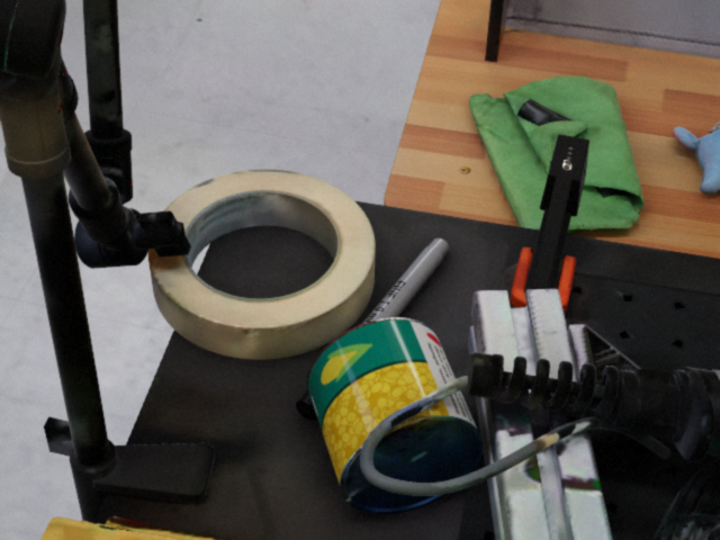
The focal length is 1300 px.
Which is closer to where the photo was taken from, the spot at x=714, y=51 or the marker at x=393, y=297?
The marker at x=393, y=297.
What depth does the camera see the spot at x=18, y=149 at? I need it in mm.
~462mm.
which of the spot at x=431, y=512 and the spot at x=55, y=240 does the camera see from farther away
The spot at x=431, y=512.
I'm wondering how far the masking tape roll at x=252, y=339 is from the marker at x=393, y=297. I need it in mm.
~75mm.
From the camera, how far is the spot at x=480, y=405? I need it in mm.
~585mm.
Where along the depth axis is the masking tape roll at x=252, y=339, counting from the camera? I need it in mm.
~625mm.
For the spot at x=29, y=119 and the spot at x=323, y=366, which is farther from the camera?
The spot at x=323, y=366.
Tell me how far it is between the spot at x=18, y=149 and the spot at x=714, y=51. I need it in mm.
~745mm.
